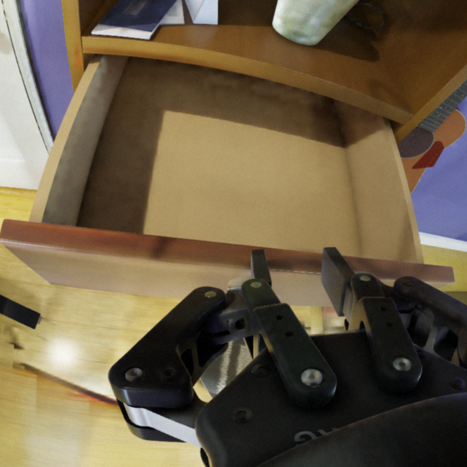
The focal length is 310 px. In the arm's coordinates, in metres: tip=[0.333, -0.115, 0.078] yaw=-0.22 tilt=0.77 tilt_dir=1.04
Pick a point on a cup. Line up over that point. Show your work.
Cup: at (307, 0)
Where the gripper would land: (250, 292)
Error right in the image ~ 0.028 m
Error up in the image ~ 0.230 m
Image right, in the arm's axes = (cos(yaw), sin(yaw)) = (cos(-0.22), sin(-0.22)) = (0.976, -0.218)
Image up, in the arm's axes = (-sin(yaw), cos(yaw)) = (0.218, 0.976)
Move = error right * image right + error up * image up = 0.028 * (0.976, -0.218) + 0.230 * (0.218, 0.976) = (0.077, 0.218) m
Target = tip + move = (0.333, -0.115) + (0.077, 0.218) = (0.410, 0.103) m
Length of the move = sqrt(0.077**2 + 0.218**2) = 0.231 m
Lined up before moving (within 0.02 m)? 0.231 >= 0.02, so no
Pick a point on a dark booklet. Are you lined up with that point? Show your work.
Dark booklet: at (134, 20)
Where the gripper would land: (250, 292)
Error right in the image ~ -0.119 m
Error up in the image ~ 0.217 m
Image right, in the arm's axes = (cos(yaw), sin(yaw)) = (cos(-0.22), sin(-0.22)) = (0.976, -0.218)
Image up, in the arm's axes = (-sin(yaw), cos(yaw)) = (0.218, 0.976)
Move = error right * image right + error up * image up = -0.119 * (0.976, -0.218) + 0.217 * (0.218, 0.976) = (-0.069, 0.238) m
Target = tip + move = (0.333, -0.115) + (-0.069, 0.238) = (0.264, 0.123) m
Length of the move = sqrt((-0.069)**2 + 0.238**2) = 0.248 m
Lined up (within 0.02 m)? 0.248 >= 0.02, so no
